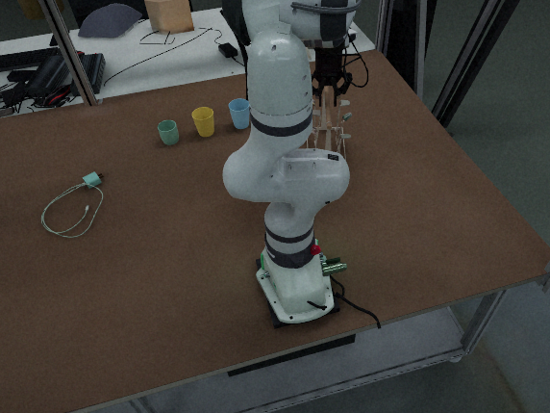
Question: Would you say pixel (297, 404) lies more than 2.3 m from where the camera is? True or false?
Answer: false

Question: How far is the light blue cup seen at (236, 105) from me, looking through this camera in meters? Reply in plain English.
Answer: Close to 1.60 m.

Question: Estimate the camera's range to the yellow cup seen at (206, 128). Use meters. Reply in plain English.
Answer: 1.55 m, roughly.

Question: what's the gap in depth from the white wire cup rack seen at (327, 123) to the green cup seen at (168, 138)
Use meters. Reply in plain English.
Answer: Roughly 0.25 m.

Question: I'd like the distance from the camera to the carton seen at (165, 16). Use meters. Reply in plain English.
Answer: It's 2.06 m away.

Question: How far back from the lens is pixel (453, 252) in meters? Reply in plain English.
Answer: I'd say 1.20 m.

